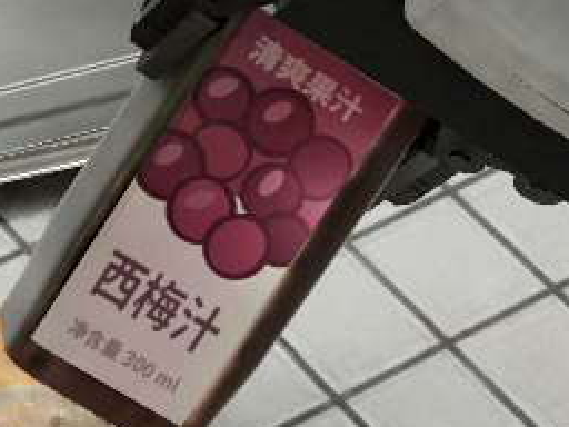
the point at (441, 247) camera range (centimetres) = 96.3
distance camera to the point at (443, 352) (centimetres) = 93.4
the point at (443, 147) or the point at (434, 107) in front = point at (434, 107)
